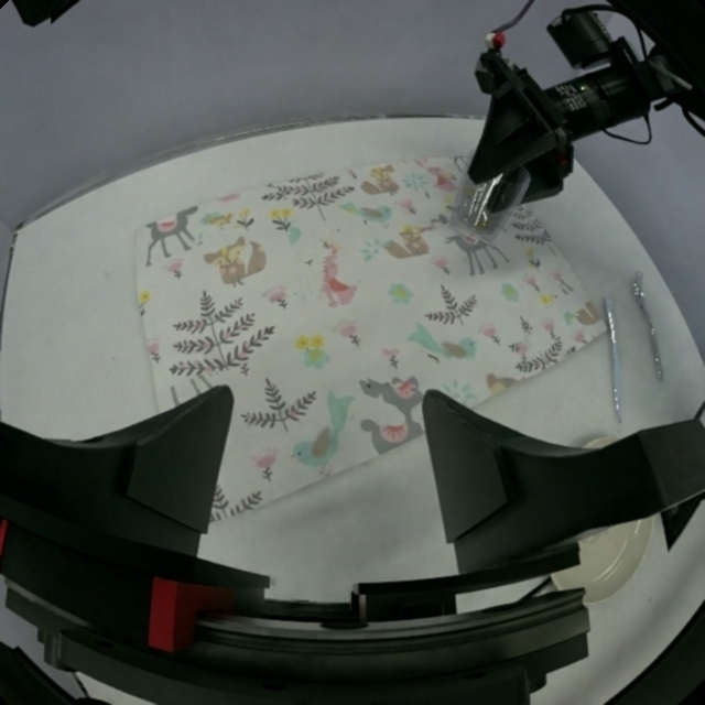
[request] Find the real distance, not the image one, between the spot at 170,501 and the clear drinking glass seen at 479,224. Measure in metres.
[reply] 0.277 metres
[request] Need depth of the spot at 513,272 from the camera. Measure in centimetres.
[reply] 39.7 centimetres
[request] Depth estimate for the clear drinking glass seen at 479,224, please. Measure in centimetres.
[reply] 25.4 centimetres
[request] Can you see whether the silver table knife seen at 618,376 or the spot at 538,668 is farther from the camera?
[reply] the silver table knife seen at 618,376
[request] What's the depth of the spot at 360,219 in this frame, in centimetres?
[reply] 39.3 centimetres
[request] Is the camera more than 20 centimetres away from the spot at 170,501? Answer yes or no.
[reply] no
